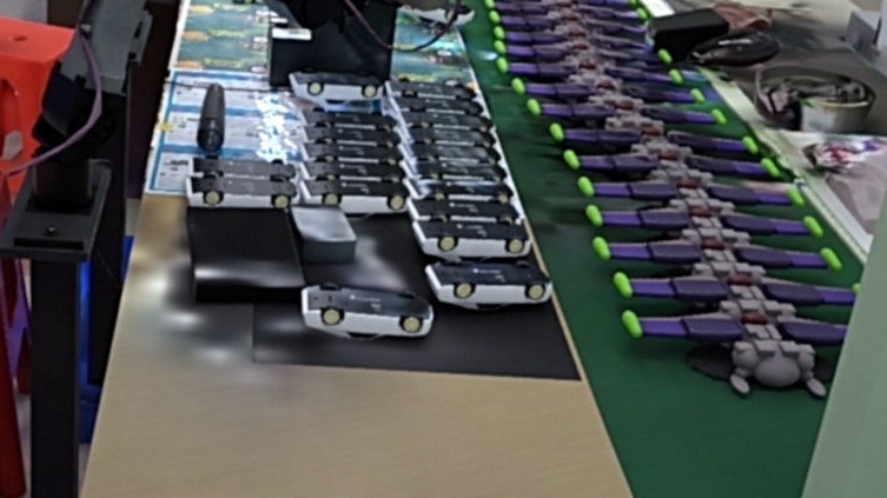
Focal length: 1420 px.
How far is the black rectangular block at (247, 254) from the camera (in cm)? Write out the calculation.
Actual size: about 11.4 cm
Opposite edges: (189, 254), (296, 254)
Size in pixels = 296 - 189 = 107 px
Depth = focal length * actual size / size in pixels = 1420 * 11.4 / 107 = 151.3 cm
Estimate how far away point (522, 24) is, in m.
2.362
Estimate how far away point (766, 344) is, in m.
1.403
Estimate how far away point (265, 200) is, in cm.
161.6
